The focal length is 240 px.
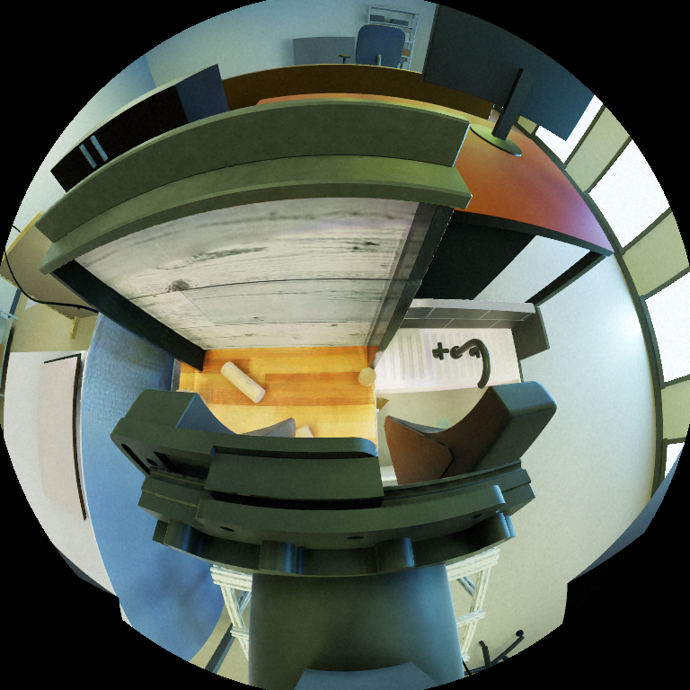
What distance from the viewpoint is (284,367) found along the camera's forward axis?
0.436 meters

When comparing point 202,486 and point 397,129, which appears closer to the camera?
point 202,486

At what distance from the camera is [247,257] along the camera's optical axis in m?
0.189

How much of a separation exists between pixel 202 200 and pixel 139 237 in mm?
107

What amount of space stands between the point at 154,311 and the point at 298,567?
0.352 m

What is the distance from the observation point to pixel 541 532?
740mm

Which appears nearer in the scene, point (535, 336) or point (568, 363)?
point (535, 336)

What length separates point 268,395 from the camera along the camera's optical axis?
1.379 ft

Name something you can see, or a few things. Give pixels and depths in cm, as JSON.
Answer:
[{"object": "laptop", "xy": [69, 365], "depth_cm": 23.7}, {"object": "long pale wooden cylinder", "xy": [255, 390], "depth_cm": 39.4}]

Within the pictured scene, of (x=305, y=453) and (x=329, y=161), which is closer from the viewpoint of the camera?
(x=305, y=453)

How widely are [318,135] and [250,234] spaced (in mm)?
97

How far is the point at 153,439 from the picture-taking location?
35 mm

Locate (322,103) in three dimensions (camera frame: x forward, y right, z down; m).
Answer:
(0.071, -0.010, -0.109)

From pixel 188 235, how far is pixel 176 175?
0.210 ft

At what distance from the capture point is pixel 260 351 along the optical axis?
444mm

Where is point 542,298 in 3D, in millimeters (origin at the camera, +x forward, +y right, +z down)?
(753, 803, -189)

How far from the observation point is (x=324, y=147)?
3.77 inches

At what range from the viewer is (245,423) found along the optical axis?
15.87 inches
